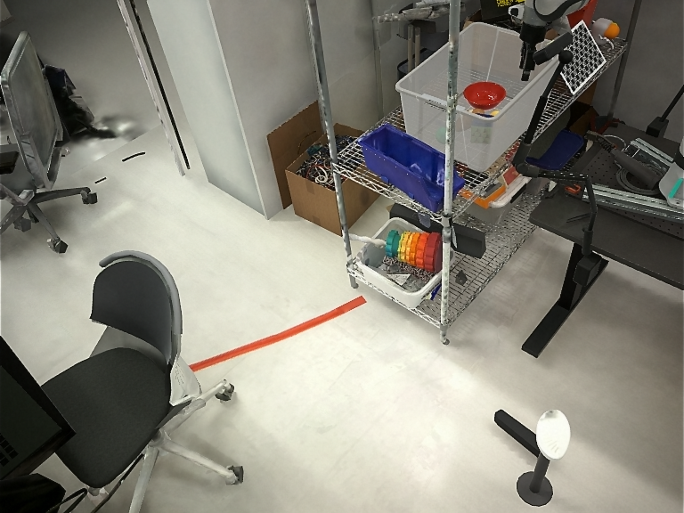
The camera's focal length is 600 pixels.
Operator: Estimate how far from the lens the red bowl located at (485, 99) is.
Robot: ~2.36 m
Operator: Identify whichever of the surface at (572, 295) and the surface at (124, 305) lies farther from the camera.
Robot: The surface at (572, 295)
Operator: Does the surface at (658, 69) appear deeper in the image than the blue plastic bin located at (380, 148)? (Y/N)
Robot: Y
